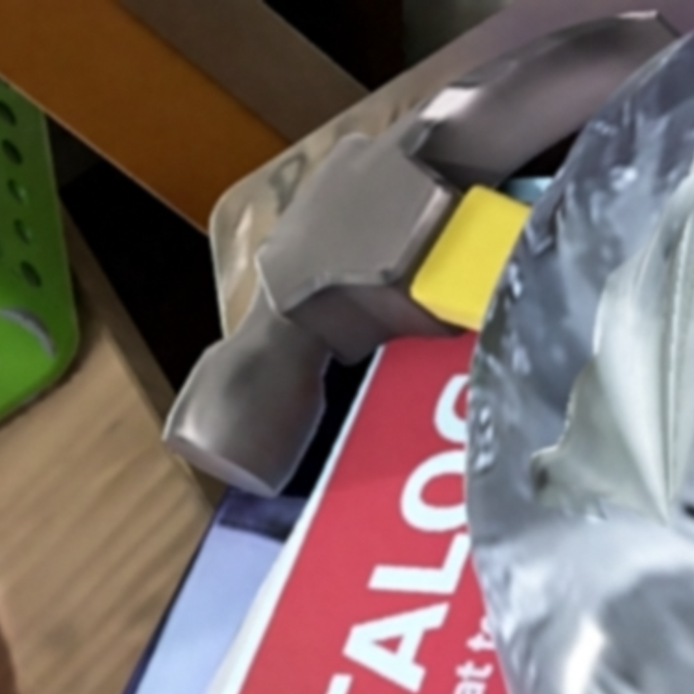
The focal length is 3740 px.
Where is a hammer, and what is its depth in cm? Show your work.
Position in the image: (335, 272)
Opposite edges: (220, 479), (570, 26)
Size in the image = √((570 − 220)² + (479 − 26)²) = 572 px
Physical size ≈ 10.8 cm
Distance from the camera = focal length × physical size ÷ size in the image = 3740 × 10.8 ÷ 572 = 70.6 cm
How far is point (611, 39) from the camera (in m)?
0.69
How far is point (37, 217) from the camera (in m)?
0.96
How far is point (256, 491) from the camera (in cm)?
72.4
